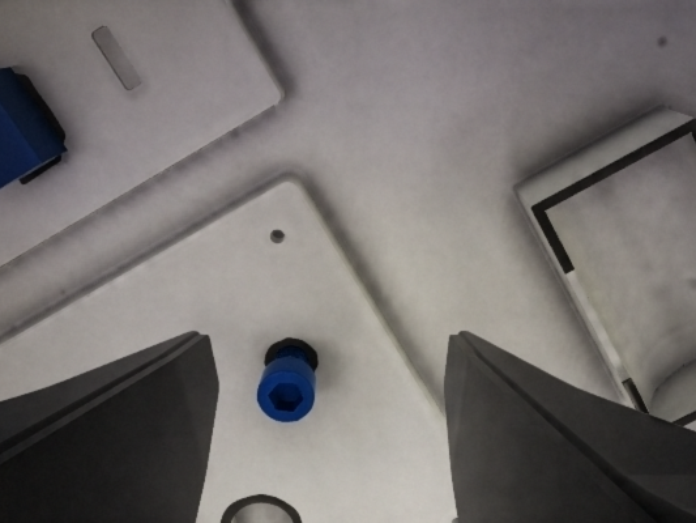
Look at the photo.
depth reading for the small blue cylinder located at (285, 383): 18.5cm
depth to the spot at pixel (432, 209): 19.6cm
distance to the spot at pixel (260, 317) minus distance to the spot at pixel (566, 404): 13.4cm
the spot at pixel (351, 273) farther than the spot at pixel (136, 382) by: 11.9cm
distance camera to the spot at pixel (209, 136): 18.2cm
